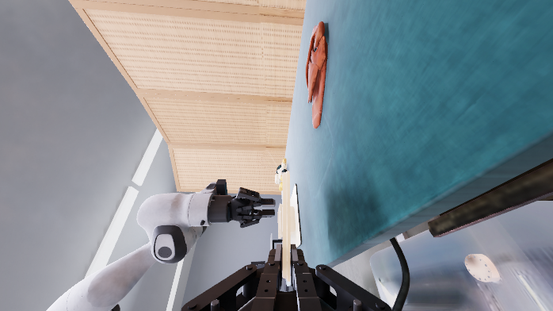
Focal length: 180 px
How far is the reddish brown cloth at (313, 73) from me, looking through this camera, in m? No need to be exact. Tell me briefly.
The camera is separated from the reddish brown cloth at (313, 73) by 0.4 m.
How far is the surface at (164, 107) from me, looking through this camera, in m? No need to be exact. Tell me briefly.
The camera is separated from the surface at (164, 107) by 1.3 m.
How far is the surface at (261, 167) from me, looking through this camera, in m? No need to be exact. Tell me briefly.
The camera is separated from the surface at (261, 167) by 1.7 m.
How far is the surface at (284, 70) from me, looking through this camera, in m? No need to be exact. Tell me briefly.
The camera is separated from the surface at (284, 70) by 1.1 m.
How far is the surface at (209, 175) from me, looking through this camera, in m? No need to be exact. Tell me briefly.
The camera is separated from the surface at (209, 175) by 1.7 m.
